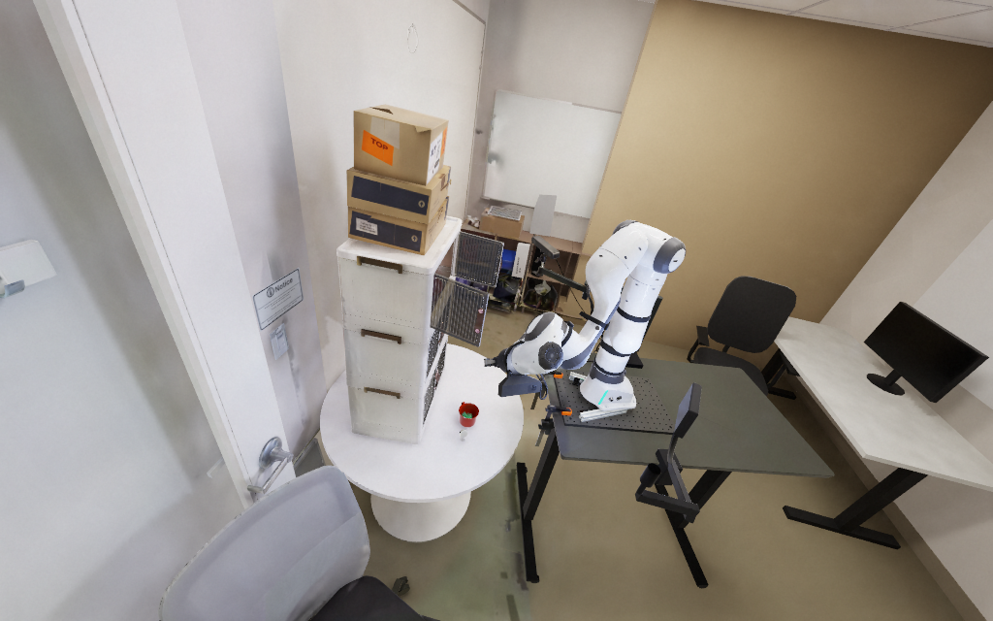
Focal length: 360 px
Measured across, the cardboard box seen at x=398, y=131 comes to 29.1 cm.
Of the white storage cabinet seen at x=384, y=350 and the brown cardboard box seen at x=383, y=194, the lower depth value goes to the brown cardboard box.
